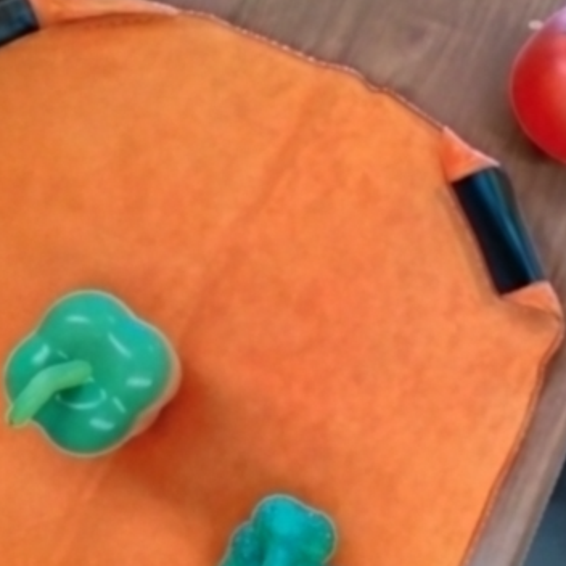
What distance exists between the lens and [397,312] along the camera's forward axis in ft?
0.68

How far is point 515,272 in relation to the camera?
203mm

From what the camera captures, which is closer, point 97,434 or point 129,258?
point 97,434

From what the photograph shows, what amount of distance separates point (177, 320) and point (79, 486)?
0.07m

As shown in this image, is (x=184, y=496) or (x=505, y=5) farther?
(x=505, y=5)

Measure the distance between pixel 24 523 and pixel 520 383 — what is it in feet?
0.64

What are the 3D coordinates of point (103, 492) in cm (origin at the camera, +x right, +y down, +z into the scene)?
(-6.8, 7.9, 19.0)

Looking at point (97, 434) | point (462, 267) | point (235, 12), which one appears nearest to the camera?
point (97, 434)

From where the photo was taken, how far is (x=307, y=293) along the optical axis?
0.685 feet

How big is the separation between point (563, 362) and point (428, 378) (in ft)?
0.18

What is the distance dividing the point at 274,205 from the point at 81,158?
8.1cm

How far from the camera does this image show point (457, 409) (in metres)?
0.20

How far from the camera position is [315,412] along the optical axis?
199mm

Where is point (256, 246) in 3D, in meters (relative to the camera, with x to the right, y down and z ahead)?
(-0.011, -0.014, 0.212)

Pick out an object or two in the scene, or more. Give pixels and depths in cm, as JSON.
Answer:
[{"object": "green bell pepper", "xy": [111, 365], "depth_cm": 14.7}]

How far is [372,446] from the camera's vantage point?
0.20m

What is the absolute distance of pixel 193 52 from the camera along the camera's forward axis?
22.7cm

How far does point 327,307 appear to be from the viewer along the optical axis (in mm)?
208
